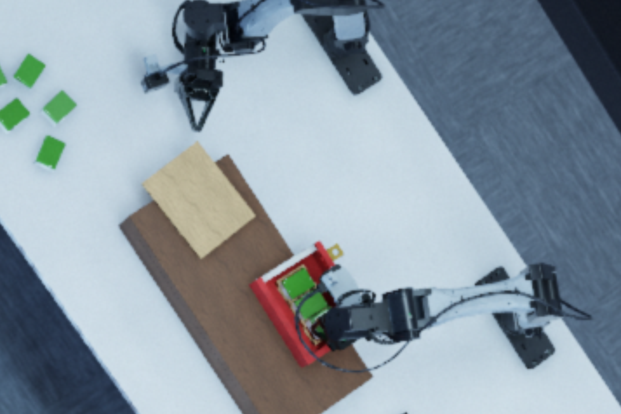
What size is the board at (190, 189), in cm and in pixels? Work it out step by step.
True size ≈ 16.8 cm
Edge pixels: (168, 161), (227, 237)
Apparent size = √((227 - 168)² + (237 - 161)²) = 96 px
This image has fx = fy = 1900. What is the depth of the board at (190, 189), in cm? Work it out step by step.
Depth = focal length · true size / apparent size = 1900 · 16.8 / 96 = 332.5 cm
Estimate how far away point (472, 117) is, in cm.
451.2
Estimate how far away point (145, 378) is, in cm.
339.4
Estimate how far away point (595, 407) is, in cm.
371.2
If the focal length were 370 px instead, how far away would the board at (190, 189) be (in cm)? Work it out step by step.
Depth = focal length · true size / apparent size = 370 · 16.8 / 96 = 64.8 cm
